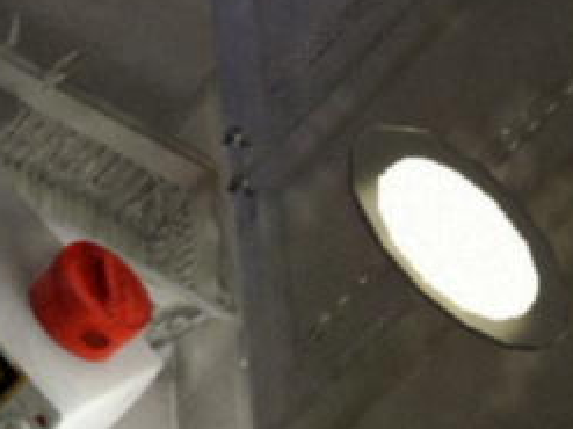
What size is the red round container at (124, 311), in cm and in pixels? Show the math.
Real size ≈ 11.8 cm
Edge pixels: (50, 262), (129, 341)
Size in the image = √((129 - 50)² + (341 - 262)²) = 112 px
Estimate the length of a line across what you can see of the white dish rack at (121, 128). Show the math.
Real size ≈ 39.8 cm
Edge pixels: (22, 53), (222, 322)
Size in the image = √((222 - 22)² + (322 - 53)²) = 335 px
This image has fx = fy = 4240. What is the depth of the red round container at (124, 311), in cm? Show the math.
Depth = focal length × real size / size in the image = 4240 × 11.8 / 112 = 446.7 cm
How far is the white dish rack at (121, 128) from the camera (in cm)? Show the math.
Depth = focal length × real size / size in the image = 4240 × 39.8 / 335 = 503.7 cm
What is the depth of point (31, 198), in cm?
496.4
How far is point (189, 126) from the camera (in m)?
5.193
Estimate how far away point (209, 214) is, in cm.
496.4
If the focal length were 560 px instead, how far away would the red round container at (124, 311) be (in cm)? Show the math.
Depth = focal length × real size / size in the image = 560 × 11.8 / 112 = 59.0 cm
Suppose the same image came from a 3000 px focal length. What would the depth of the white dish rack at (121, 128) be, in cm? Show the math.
Depth = focal length × real size / size in the image = 3000 × 39.8 / 335 = 356.4 cm
